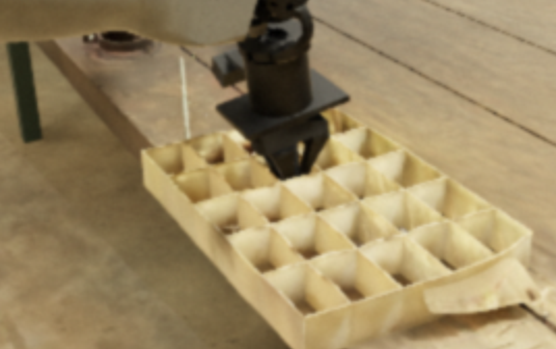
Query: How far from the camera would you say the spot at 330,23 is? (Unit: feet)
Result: 4.5 ft from the camera.
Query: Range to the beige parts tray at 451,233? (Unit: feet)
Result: 2.6 ft or so.
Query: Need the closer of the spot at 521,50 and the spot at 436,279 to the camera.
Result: Looks like the spot at 436,279.
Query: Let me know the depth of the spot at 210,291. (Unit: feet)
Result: That's 7.2 ft.
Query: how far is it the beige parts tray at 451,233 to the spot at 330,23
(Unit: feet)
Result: About 2.1 ft.
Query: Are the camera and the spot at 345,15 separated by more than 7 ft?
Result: no
